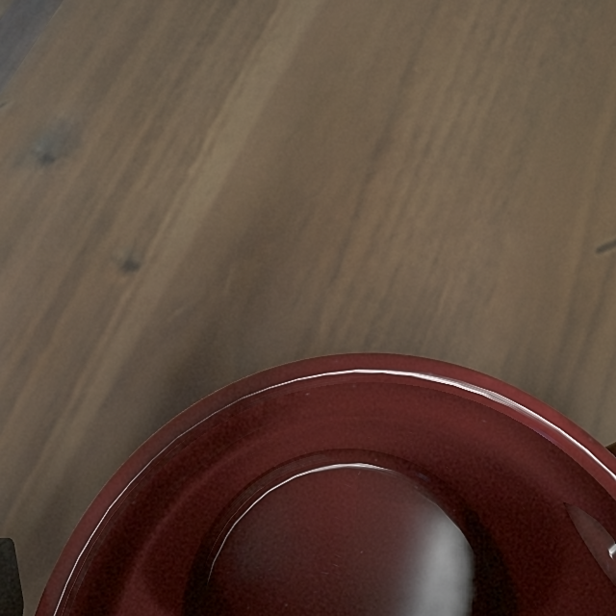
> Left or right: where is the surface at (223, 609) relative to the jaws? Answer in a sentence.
For alignment with the surface at (223, 609), the direction of travel is left.
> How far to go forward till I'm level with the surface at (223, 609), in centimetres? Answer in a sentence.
Counting only the direction the gripper points, the surface at (223, 609) is ahead of the jaw tips by 3.7 centimetres.
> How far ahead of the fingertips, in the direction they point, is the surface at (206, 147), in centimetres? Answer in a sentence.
The axial distance from the jaws to the surface at (206, 147) is 11.3 centimetres.
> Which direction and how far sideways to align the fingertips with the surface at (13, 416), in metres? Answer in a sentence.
Measured sideways from the fingers, the position of the surface at (13, 416) is 0.081 metres to the left.
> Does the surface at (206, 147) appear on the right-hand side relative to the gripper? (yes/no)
No
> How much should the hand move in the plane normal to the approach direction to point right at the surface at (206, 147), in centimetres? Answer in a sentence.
The sideways and vertical offset from the gripper's axis to the surface at (206, 147) is 3.5 centimetres to the left and 5.6 centimetres up.
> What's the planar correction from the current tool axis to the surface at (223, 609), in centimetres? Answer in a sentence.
The in-plane displacement from the gripper axis to the surface at (223, 609) amounts to 2.4 centimetres to the left and 4.1 centimetres down.
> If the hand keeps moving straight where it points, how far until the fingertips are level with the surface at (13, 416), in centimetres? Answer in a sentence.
The remaining forward travel before the fingers are even with the surface at (13, 416) is 6.8 centimetres.
